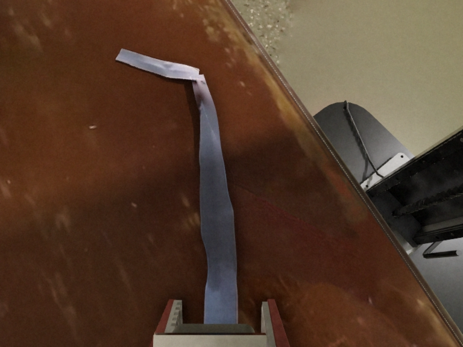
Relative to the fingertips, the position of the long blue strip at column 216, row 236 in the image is higher.
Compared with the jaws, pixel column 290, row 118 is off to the right.
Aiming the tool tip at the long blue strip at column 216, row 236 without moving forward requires 0.2 inches left and 1.4 inches up.
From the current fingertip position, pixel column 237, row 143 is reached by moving 0.4 inches right, 3.3 inches up and 2.3 inches forward.
